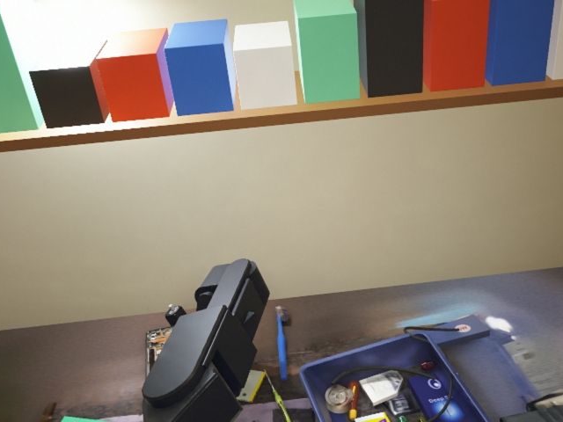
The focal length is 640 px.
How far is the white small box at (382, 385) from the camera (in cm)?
120.0
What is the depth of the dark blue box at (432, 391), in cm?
114.0
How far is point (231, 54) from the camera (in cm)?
107.9
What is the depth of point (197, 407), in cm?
76.8
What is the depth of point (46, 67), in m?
0.946
